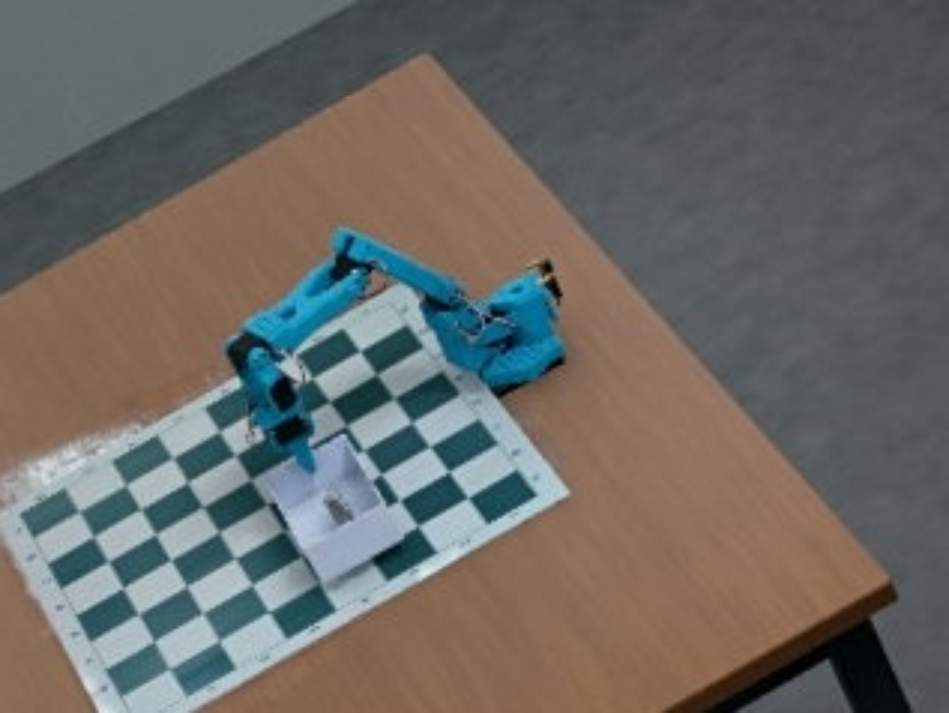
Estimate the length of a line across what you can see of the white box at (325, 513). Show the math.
Real size ≈ 9.4 cm
Endpoints: (293, 532), (373, 486)
Size in pixels = √((373 − 293)² + (532 − 486)²) = 92 px
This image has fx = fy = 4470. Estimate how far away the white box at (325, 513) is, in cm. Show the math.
Distance = focal length × real size / size in pixels = 4470 × 9.4 / 92 = 456.7 cm
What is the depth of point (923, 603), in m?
5.221
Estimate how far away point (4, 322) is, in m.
5.119
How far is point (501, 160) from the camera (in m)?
4.917
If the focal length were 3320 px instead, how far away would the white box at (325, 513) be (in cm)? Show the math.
Distance = focal length × real size / size in pixels = 3320 × 9.4 / 92 = 339.2 cm
